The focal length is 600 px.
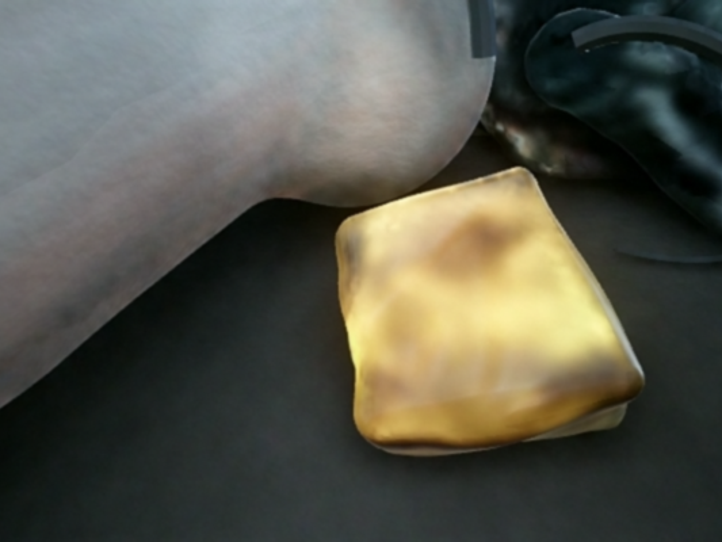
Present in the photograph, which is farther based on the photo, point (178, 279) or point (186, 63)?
point (178, 279)

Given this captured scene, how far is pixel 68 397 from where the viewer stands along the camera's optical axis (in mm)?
159

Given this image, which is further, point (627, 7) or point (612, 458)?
point (627, 7)

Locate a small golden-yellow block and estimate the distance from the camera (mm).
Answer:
[432, 332], 117 mm

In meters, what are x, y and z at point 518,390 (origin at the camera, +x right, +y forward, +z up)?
(0.027, 0.106, -0.021)

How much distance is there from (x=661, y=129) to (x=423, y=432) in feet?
0.360

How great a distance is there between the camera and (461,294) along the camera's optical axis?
0.118 meters

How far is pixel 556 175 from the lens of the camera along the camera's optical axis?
210 mm

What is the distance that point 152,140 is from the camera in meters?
0.104

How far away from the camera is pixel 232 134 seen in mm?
122

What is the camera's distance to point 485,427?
108mm

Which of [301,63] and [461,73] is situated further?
[461,73]

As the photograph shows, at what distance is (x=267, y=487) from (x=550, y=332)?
0.224ft

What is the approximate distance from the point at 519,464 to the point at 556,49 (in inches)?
4.53

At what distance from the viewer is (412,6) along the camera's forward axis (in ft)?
0.474

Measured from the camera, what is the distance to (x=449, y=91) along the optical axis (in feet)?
0.511

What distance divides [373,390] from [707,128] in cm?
11.6

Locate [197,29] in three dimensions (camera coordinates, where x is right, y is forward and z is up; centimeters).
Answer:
(-3.0, 10.8, 4.4)
